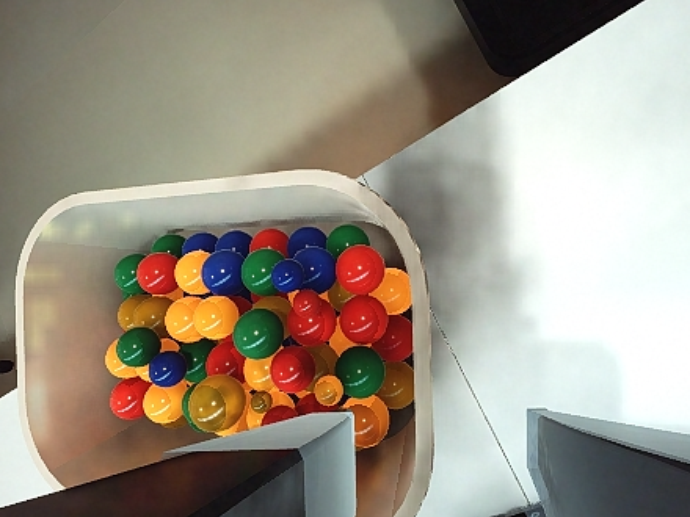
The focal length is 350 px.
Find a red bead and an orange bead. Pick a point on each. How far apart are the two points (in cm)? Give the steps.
Red bead: at (295, 378), depth ≈ 11.3 cm
Orange bead: at (209, 325), depth ≈ 12.1 cm
Gap across the image ≈ 3.6 cm
Depth gap = 12.1 − 11.3 = 0.8 cm
Straight-line distance = √(gap across the image² + depth gap²) = √(3.6² + 0.8²) = 3.7 cm
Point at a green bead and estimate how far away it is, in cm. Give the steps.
Location: (145, 343)
Edge pixels: (124, 332), (151, 360)
Size in pixels = √((151 − 124)² + (360 − 332)²) = 39 px
Actual size ≈ 1.5 cm
Distance = focal length × actual size / size in pixels = 350 × 1.5 / 39 = 13.5 cm
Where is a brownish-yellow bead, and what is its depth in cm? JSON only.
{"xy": [221, 392], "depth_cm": 12.0}
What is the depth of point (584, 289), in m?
0.132
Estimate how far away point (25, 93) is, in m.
1.296
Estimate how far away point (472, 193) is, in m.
0.143
